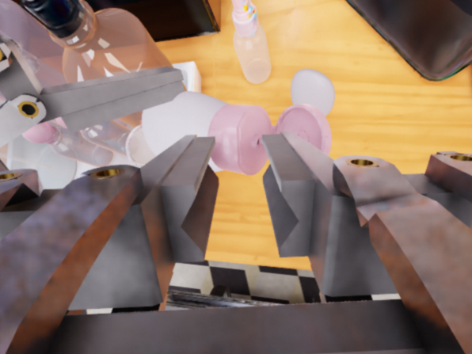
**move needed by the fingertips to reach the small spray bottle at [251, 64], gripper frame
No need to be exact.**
0.01 m right, 0.05 m up and 0.20 m forward

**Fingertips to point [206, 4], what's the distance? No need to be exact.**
0.27 m

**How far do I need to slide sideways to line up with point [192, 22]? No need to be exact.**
0.05 m left

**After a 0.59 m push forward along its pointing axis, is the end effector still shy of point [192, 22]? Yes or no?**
no

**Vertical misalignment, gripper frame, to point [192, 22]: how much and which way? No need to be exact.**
0.09 m up

